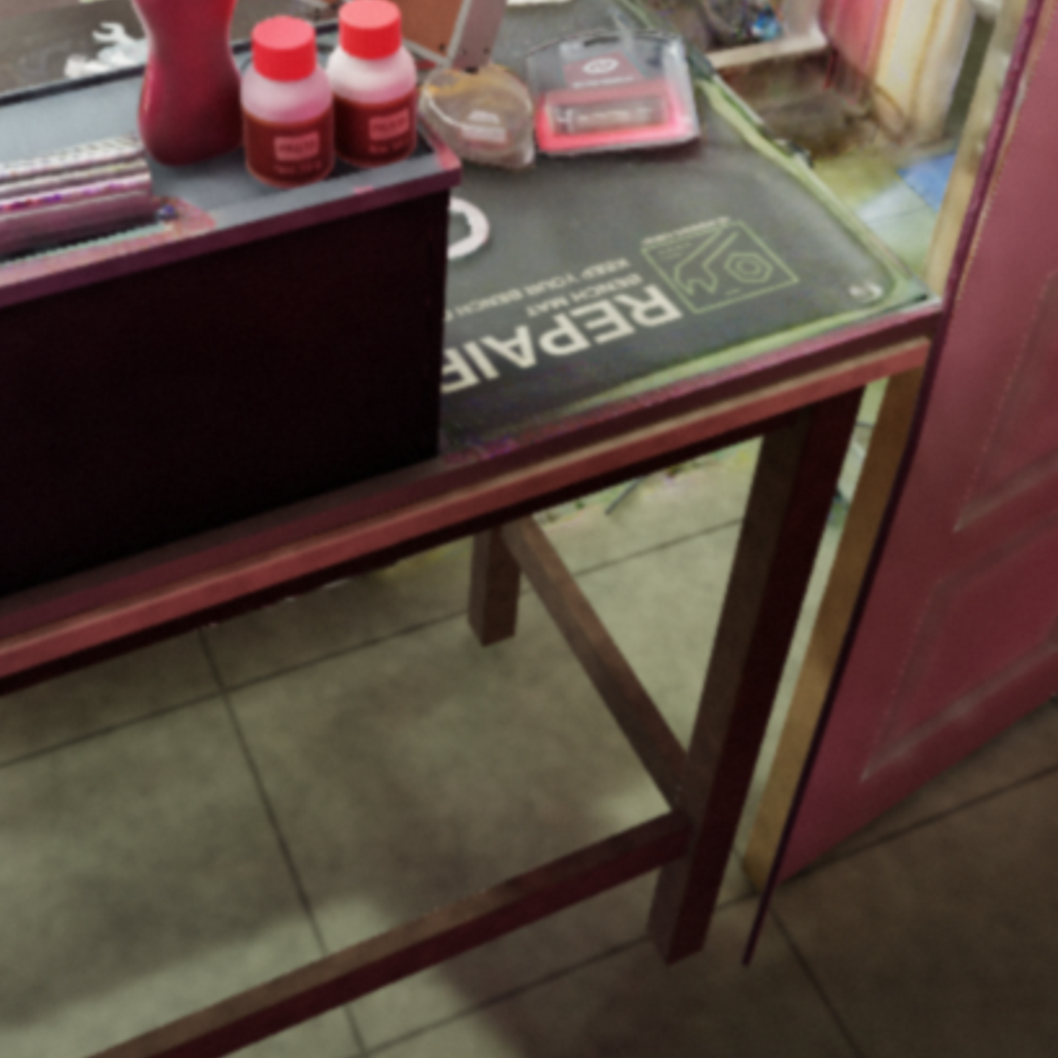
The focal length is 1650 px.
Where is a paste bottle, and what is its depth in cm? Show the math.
Position in the image: (296, 138)
Opposite edges: (243, 126), (333, 126)
Span in pixels = 333 - 243 = 90 px
Physical span ~ 3.9 cm
Distance = focal length * physical span / span in pixels = 1650 * 3.9 / 90 = 71.5 cm
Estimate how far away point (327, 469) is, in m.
0.852
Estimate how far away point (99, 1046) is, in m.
1.429
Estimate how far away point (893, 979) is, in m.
1.494
